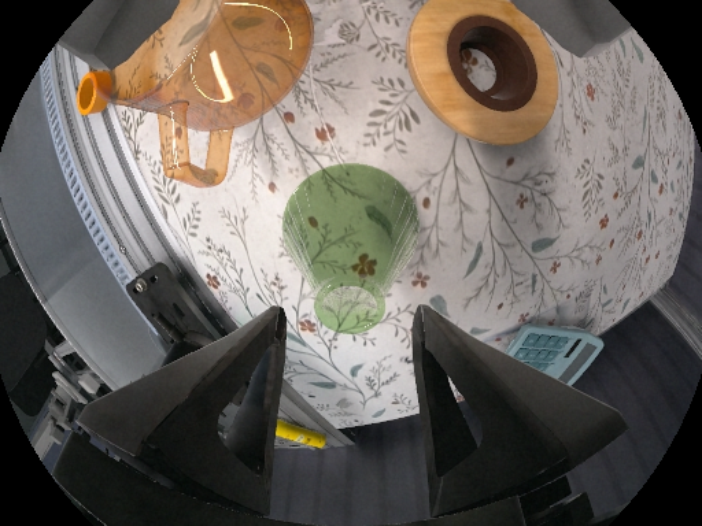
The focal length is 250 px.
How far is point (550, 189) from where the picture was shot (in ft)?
0.501

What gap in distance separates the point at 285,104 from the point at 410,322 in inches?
7.69

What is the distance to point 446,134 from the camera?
0.460ft

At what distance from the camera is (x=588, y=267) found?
7.40 inches

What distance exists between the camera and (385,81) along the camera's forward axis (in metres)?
0.125

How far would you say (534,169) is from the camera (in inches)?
5.76

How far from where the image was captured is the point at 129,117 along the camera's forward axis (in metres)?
0.123

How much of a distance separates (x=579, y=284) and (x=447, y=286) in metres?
0.172

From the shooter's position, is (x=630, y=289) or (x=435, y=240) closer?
(x=435, y=240)

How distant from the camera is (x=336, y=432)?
0.342 m

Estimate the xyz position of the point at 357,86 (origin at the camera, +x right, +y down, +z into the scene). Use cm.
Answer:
(0.4, -10.6, 12.7)

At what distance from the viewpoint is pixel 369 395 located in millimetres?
274

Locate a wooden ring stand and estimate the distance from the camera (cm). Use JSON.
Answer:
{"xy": [439, 43], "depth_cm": 9.0}

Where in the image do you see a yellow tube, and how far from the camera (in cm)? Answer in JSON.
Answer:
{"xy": [302, 433], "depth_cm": 31.6}

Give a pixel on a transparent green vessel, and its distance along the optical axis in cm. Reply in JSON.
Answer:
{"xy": [362, 232], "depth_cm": 11.7}

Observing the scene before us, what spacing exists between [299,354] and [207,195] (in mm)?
169

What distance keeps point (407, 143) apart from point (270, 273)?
0.137m

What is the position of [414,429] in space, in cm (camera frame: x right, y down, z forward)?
(10.9, 28.4, 35.8)

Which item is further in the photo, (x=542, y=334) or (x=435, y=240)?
(x=542, y=334)

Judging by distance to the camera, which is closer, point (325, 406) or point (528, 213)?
point (528, 213)
